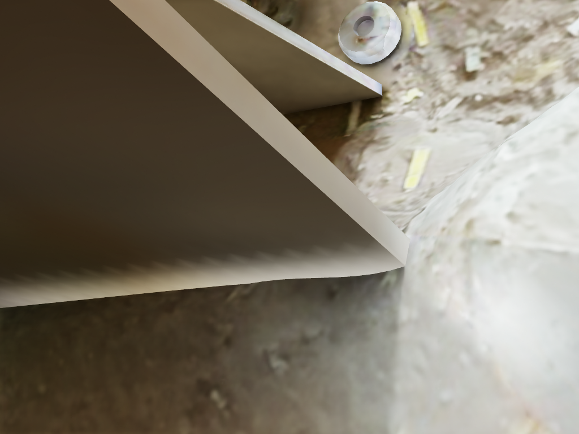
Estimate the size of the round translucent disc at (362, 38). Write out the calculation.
Physical size ≈ 7.8 cm
Endpoints: (346, 55), (392, 9)
Size in the image = √((392 - 346)² + (55 - 9)²) = 65 px
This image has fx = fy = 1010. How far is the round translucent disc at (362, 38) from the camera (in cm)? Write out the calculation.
Depth = focal length · physical size / size in the image = 1010 · 7.8 / 65 = 121.2 cm
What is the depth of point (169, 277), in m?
1.03
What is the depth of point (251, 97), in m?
0.68
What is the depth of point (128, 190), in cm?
80.9
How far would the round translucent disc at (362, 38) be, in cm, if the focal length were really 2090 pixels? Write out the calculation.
Depth = focal length · physical size / size in the image = 2090 · 7.8 / 65 = 250.8 cm
